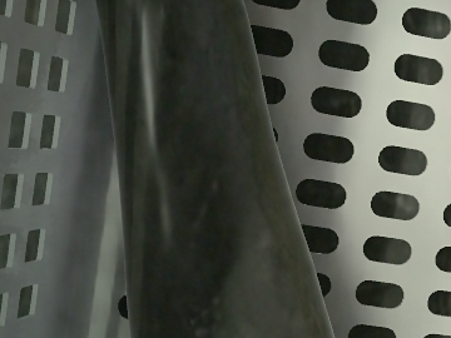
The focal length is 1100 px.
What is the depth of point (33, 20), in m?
0.218
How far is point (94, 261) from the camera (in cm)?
21.9
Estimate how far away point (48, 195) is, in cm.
20.2
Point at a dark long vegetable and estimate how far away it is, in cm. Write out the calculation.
Position in the image: (232, 318)
Endpoints: (124, 262), (305, 241)
Size in the image = √((305 - 124)² + (262 - 241)²) = 182 px
True size ≈ 3.4 cm
Distance = focal length · true size / size in the image = 1100 · 3.4 / 182 = 20.5 cm
